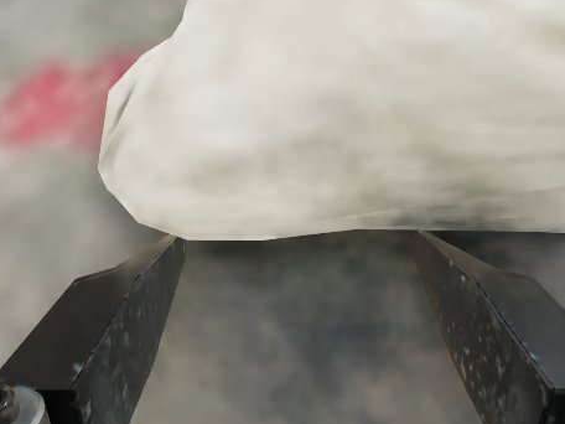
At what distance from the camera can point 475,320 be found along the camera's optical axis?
3.02 inches

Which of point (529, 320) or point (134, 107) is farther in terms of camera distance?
point (134, 107)

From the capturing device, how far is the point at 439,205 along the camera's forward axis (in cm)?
8.0

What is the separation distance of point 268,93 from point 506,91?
0.047 meters

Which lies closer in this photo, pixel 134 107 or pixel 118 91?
pixel 134 107

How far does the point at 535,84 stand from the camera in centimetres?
8.1

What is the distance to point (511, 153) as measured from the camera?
0.258ft

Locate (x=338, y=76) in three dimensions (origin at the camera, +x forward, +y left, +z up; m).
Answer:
(0.085, -0.011, 0.028)

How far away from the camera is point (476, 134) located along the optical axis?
7.9cm

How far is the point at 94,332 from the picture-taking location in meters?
0.066

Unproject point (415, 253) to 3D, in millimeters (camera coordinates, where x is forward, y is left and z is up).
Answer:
(112, -35, -11)

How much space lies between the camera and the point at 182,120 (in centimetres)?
9.3

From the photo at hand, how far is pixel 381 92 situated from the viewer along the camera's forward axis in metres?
0.082

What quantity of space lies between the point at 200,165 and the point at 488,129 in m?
0.057

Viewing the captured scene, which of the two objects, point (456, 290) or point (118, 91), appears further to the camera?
point (118, 91)

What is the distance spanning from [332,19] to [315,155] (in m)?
0.033

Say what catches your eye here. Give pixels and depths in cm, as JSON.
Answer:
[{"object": "large off-white chunk", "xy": [462, 91], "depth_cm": 8.1}]

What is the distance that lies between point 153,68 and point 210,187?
0.162ft
